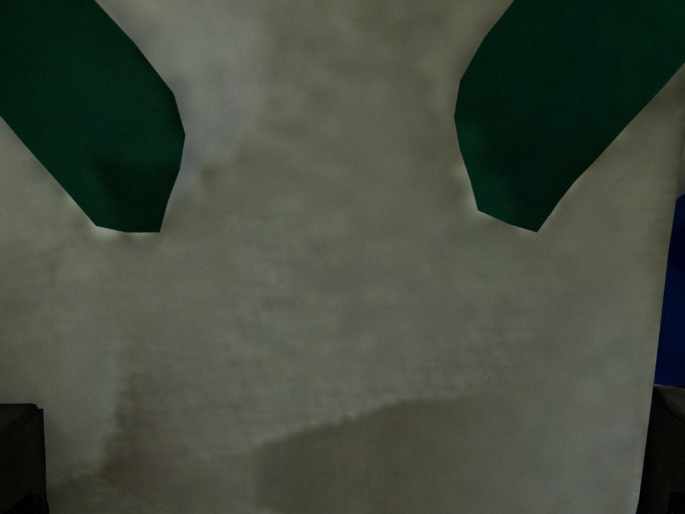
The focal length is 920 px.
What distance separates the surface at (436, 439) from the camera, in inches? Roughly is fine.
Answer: 4 in.
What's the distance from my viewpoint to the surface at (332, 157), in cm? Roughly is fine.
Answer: 10 cm.
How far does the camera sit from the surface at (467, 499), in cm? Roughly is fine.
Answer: 11 cm.
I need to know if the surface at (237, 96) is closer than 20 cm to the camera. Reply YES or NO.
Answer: YES.
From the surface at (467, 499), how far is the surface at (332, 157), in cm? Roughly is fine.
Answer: 4 cm.
